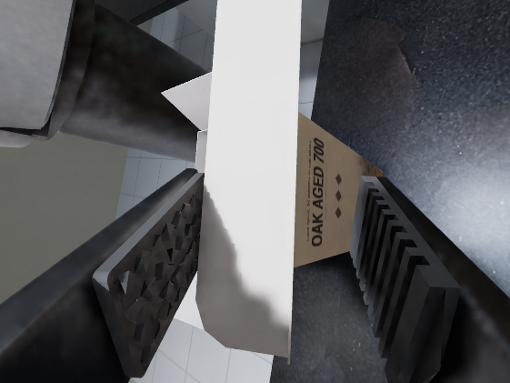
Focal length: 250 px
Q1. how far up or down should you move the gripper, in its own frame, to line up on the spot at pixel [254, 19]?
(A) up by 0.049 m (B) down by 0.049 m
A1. A

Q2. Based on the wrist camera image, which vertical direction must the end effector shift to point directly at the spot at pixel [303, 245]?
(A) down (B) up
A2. A

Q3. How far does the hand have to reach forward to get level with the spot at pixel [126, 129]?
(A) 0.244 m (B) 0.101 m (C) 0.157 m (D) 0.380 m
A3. A

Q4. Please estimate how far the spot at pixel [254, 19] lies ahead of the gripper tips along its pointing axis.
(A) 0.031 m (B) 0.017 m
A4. B

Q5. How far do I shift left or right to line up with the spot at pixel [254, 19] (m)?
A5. left by 0.008 m

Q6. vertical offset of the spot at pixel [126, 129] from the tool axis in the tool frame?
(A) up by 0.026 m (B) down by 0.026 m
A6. B

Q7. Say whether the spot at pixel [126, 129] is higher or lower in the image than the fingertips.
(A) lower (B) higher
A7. B

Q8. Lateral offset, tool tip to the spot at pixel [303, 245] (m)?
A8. right by 0.008 m

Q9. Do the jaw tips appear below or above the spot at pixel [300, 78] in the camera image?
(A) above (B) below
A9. B

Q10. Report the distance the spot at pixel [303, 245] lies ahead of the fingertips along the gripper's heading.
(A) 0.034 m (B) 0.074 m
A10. B

